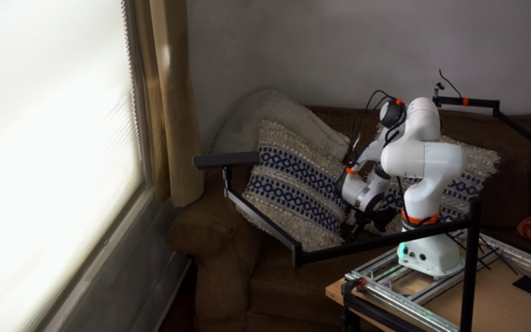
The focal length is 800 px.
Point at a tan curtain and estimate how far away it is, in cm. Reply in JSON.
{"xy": [171, 78], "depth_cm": 280.9}
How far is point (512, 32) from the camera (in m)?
3.417
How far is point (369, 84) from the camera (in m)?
3.635
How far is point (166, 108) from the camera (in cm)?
284.9
